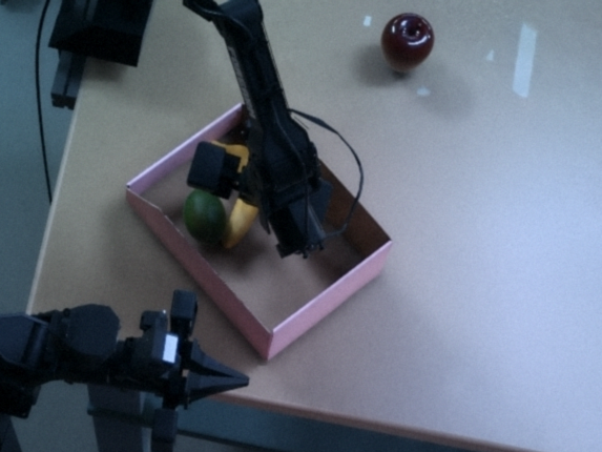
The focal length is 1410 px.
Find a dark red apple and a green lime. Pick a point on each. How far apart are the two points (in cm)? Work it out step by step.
Dark red apple: pixel (413, 41), depth ≈ 199.3 cm
Green lime: pixel (206, 216), depth ≈ 190.1 cm
Gap across the image ≈ 38.4 cm
Depth gap = 199.3 - 190.1 = 9.2 cm
Distance = √(gap across the image² + depth gap²) = √(38.4² + 9.2²) = 39.5 cm
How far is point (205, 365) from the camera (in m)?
1.630
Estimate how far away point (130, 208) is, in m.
1.965
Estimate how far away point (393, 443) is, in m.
2.470
